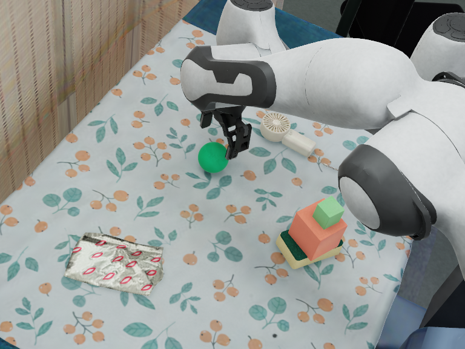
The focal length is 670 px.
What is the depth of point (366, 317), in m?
1.199
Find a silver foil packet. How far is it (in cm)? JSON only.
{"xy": [103, 262], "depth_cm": 117.3}
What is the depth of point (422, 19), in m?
2.298
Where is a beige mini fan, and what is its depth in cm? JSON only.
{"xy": [275, 123], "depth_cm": 142.8}
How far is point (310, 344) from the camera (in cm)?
114.7
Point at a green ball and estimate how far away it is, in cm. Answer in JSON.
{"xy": [212, 154], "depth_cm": 131.1}
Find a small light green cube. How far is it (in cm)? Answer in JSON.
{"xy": [326, 213], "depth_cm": 116.0}
